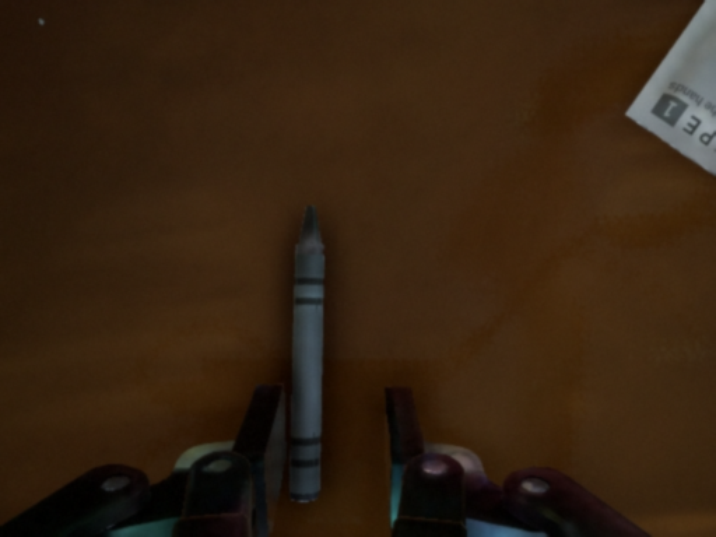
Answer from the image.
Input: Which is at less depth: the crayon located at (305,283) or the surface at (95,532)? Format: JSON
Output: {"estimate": "surface at (95,532)"}
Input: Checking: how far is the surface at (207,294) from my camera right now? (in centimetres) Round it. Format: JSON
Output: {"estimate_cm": 19}
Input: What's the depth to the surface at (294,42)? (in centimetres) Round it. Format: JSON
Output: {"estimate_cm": 20}
